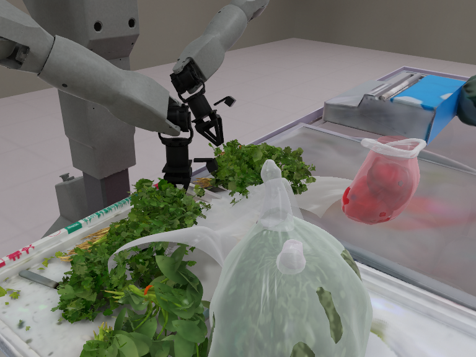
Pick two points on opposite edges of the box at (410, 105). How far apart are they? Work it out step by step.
Real span ≈ 48.1 cm
Endpoints: (348, 90), (454, 116)
Span in the image = √((454 − 348)² + (116 − 90)²) = 109 px
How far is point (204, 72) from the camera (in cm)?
126.2
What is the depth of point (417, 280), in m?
0.90
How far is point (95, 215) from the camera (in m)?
1.02
